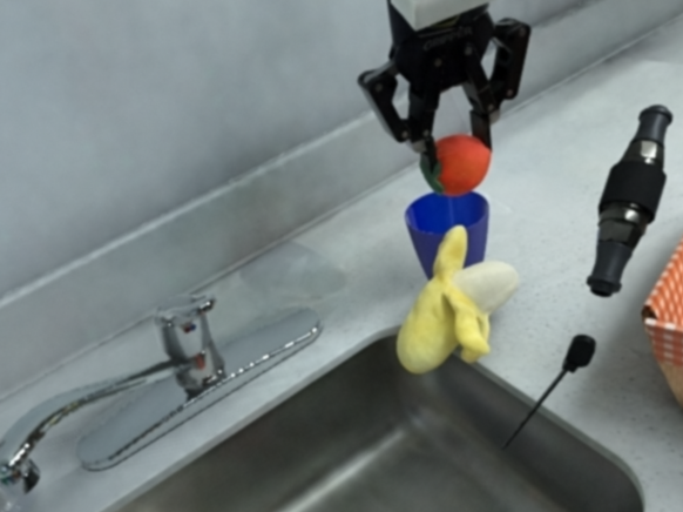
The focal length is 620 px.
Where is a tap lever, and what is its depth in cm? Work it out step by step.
Pixel: (177, 318)
Edges: (184, 295), (184, 358)
Apparent span = 358 − 295 = 63 px
Real span ≈ 5.5 cm
Depth = focal length × real span / apparent span = 620 × 5.5 / 63 = 54.1 cm
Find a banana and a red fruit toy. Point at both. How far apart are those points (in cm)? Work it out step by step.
Banana: at (441, 318), depth ≈ 51.7 cm
Red fruit toy: at (464, 164), depth ≈ 51.7 cm
Offset in the image plane ≈ 13.0 cm
Depth offset = 51.7 − 51.7 = 0.0 cm
Straight-line distance = √(offset in the image plane² + depth offset²) = √(13.0² + 0.0²) = 13.0 cm
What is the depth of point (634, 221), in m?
0.20
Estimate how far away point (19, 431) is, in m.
0.36
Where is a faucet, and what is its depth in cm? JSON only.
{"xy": [112, 432], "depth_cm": 54.1}
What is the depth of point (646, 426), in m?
0.43
